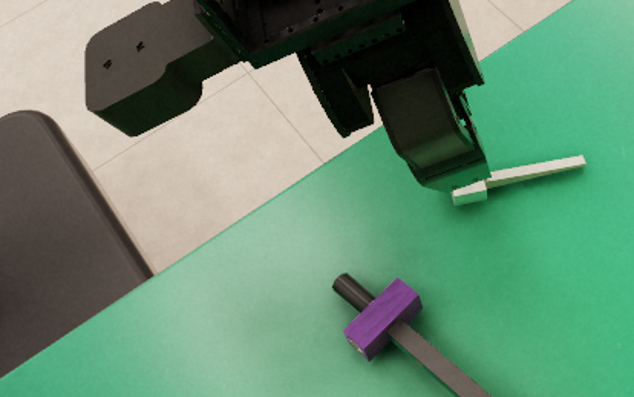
the toy near (392, 311) observed depth (feet) ... 1.7
the white bar near (480, 193) observed depth (feet) ... 1.8
pixel (418, 140) observed depth (feet) ... 1.4
pixel (71, 121) observed depth (feet) ... 5.6
